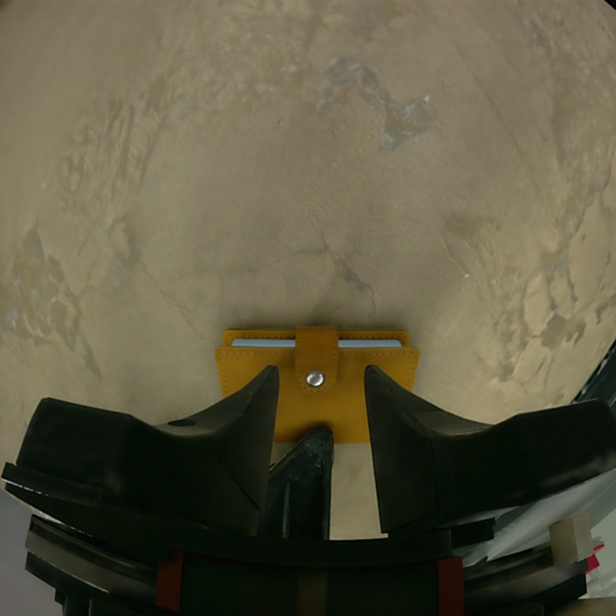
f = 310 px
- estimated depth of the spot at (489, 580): 2 centimeters
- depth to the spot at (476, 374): 18 centimeters
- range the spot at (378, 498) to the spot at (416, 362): 7 centimeters
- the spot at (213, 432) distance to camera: 6 centimeters
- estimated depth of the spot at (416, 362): 15 centimeters
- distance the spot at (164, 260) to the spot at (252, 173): 7 centimeters
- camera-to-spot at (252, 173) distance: 14 centimeters
